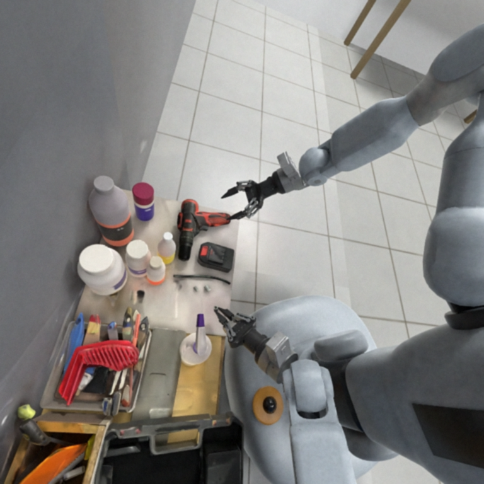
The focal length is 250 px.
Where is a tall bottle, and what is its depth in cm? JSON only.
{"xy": [114, 217], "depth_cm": 60.4}
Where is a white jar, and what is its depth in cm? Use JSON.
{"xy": [111, 274], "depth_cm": 59.8}
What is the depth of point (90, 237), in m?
0.659
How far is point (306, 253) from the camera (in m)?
1.311
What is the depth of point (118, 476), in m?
0.533
